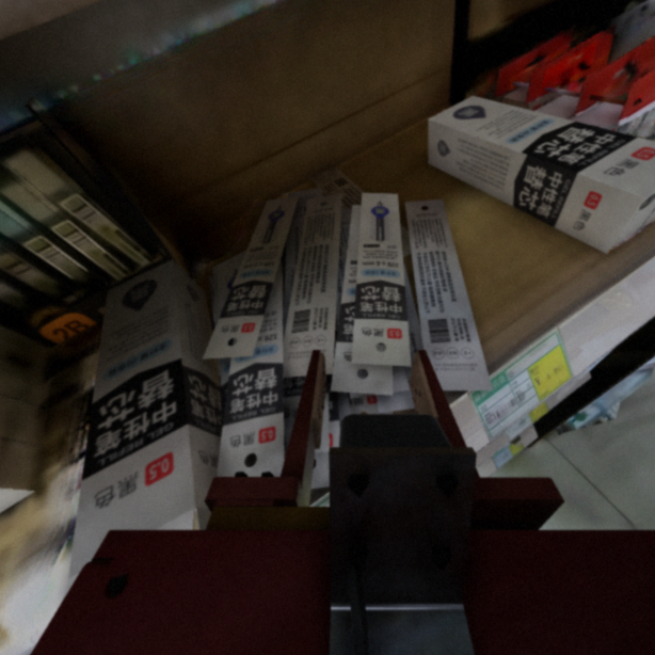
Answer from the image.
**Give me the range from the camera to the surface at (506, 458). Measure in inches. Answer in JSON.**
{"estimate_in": 22.9}

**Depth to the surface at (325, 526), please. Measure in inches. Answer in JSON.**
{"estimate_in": 3.0}

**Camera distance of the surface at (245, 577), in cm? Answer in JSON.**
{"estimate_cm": 6.6}

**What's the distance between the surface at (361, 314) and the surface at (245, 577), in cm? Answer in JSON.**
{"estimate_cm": 14.3}

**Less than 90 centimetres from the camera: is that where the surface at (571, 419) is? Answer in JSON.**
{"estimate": true}

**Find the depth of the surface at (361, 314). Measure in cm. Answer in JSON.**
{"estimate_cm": 18.7}

